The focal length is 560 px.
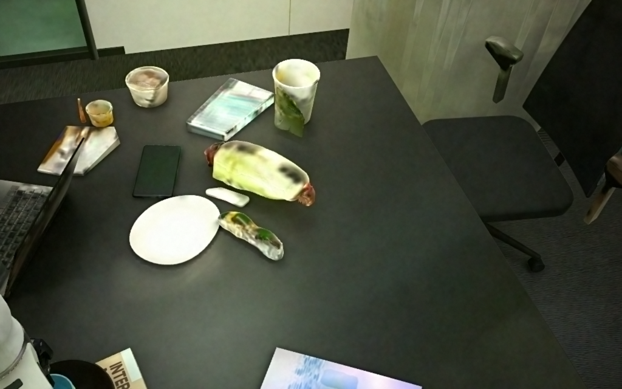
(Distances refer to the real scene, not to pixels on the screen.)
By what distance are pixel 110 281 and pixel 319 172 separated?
0.56 metres

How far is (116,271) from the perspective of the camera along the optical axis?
3.949 ft

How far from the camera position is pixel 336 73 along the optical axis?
1720 mm

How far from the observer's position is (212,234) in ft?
4.18

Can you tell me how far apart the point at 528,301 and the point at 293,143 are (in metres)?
0.70

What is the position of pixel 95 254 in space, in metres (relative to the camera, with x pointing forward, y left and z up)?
(1.229, 0.470, -0.132)

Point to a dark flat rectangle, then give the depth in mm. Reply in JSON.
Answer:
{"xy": [166, 163], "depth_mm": 1409}

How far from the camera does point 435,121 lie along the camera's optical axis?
2038 millimetres

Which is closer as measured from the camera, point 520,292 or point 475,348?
point 475,348

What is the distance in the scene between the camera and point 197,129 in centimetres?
149.2

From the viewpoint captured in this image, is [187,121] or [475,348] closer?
[475,348]

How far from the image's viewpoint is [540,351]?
114.7cm

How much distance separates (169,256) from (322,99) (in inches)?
26.21

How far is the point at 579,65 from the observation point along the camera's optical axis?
1.86m

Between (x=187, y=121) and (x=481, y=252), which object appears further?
(x=187, y=121)

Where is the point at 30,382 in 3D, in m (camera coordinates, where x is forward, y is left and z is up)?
(0.640, 0.318, -0.212)

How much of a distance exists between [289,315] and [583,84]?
130.5 cm

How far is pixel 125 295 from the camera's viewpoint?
116.7 centimetres

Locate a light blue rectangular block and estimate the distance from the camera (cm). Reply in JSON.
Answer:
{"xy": [226, 116], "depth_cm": 151.3}

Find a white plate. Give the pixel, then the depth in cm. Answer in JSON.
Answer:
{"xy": [189, 216], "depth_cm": 131.3}
